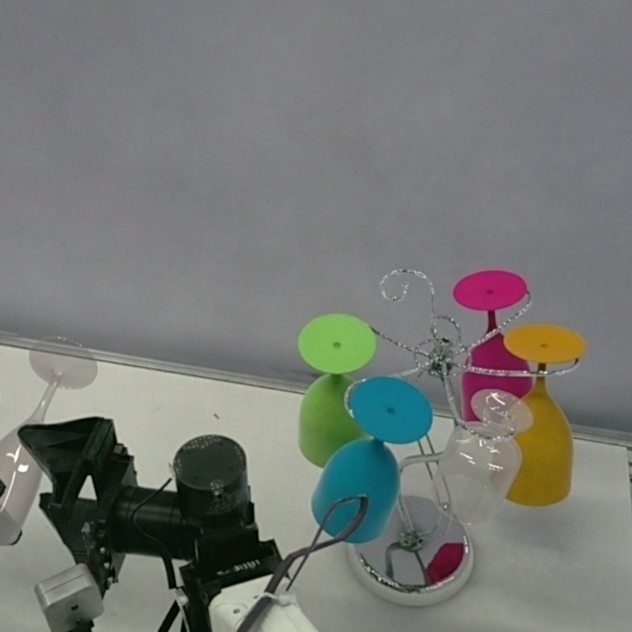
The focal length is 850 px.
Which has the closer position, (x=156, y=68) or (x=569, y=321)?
(x=156, y=68)

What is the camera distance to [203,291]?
1.203 metres

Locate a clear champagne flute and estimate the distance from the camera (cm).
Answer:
(14,468), 71.9 cm

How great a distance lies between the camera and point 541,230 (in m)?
1.028

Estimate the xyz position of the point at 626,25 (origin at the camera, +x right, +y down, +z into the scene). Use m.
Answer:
(0.310, -0.290, 0.859)

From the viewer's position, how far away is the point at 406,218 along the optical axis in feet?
3.469

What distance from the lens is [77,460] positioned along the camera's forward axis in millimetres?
699

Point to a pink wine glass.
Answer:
[505, 286]

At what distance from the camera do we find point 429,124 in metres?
0.971

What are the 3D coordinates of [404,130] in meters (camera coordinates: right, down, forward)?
(0.101, -0.213, 0.982)

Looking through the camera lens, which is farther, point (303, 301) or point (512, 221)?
point (303, 301)

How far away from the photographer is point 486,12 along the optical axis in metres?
0.880

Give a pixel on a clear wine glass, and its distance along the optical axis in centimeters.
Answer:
[479, 464], 74.1 centimeters

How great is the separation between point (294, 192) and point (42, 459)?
506mm

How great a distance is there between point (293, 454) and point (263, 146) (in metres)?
0.412

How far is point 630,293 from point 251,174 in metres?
0.497

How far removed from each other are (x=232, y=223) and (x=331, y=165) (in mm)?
166

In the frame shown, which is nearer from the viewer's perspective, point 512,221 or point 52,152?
point 512,221

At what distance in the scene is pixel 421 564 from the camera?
0.990 meters

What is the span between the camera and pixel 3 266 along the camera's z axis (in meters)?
1.257

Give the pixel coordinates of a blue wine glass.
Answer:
(378, 400)
